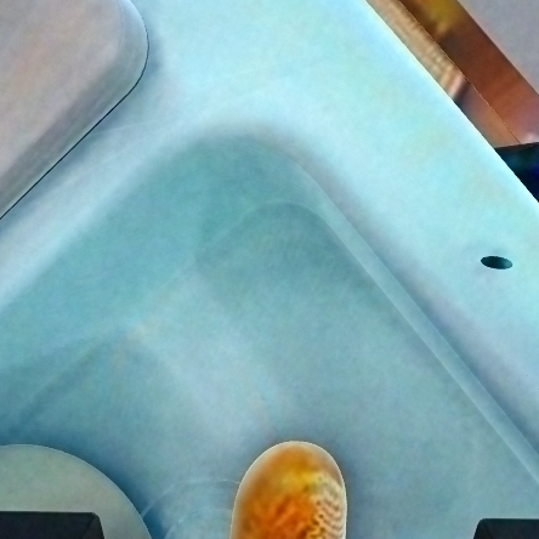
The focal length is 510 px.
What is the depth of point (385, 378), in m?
0.148
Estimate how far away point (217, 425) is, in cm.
15.8
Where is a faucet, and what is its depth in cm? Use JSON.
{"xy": [0, 43], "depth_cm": 9.2}
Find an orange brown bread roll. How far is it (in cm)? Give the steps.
Position in the image: (277, 510)
Endpoints: (230, 528), (345, 528)
Size in pixels = 345 - 230 = 115 px
Actual size ≈ 3.0 cm
Distance = focal length · actual size / size in pixels = 510 · 3.0 / 115 = 13.3 cm
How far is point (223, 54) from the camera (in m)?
0.093
